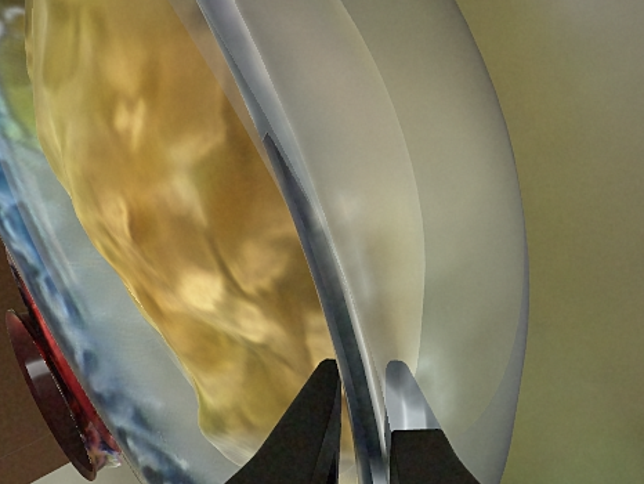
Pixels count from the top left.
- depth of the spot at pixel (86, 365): 0.251 meters.
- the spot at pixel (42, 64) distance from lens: 0.166 meters.
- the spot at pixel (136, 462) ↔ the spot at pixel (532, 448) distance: 0.141 meters.
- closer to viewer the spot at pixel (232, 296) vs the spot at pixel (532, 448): The spot at pixel (232, 296).
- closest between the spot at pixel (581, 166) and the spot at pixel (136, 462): The spot at pixel (581, 166).
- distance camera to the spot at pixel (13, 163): 0.243 meters.
